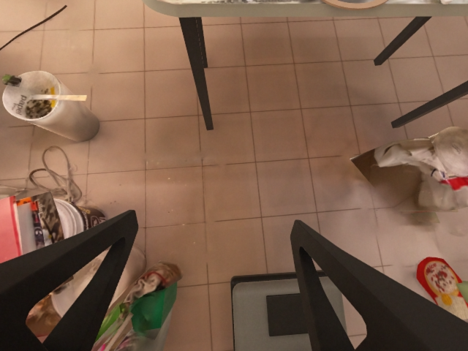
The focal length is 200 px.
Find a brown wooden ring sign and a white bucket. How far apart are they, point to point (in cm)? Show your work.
Brown wooden ring sign: at (346, 5), depth: about 31.8 cm
White bucket: at (74, 118), depth: about 93.2 cm
Gap in the image plane: about 92.3 cm
Depth gap = 93.2 - 31.8 = 61.4 cm
Total distance = sqrt(gap in the image plane^2 + depth gap^2) = sqrt(92.3^2 + 61.4^2) = 110.9 cm
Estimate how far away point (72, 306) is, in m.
0.083
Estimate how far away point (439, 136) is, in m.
0.859
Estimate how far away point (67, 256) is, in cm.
6.5
